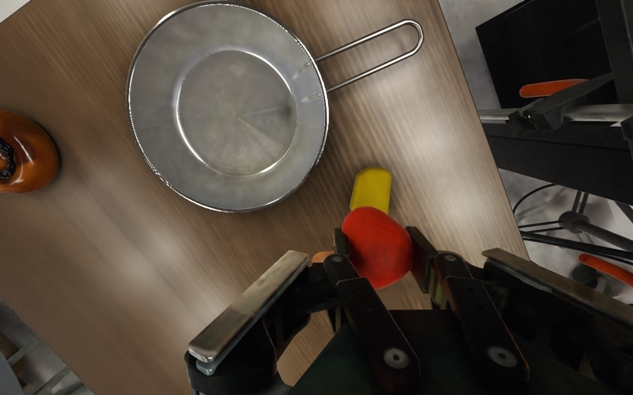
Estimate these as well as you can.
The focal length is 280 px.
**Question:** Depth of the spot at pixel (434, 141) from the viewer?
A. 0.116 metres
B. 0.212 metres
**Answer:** B. 0.212 metres

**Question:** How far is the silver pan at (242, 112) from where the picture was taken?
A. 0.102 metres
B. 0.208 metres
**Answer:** B. 0.208 metres

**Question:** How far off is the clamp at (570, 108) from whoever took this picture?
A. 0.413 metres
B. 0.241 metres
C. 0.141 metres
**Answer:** B. 0.241 metres

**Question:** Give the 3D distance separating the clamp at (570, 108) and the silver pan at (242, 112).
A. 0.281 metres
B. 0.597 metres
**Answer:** A. 0.281 metres

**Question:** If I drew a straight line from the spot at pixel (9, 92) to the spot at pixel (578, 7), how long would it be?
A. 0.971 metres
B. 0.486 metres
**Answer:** A. 0.971 metres

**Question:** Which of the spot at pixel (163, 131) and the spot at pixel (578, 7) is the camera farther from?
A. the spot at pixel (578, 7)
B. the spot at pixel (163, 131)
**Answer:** A. the spot at pixel (578, 7)

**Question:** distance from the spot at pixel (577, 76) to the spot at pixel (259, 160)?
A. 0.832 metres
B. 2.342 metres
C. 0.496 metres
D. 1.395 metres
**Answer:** A. 0.832 metres

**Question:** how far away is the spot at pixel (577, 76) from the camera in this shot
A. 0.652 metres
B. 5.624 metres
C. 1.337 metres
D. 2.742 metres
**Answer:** A. 0.652 metres

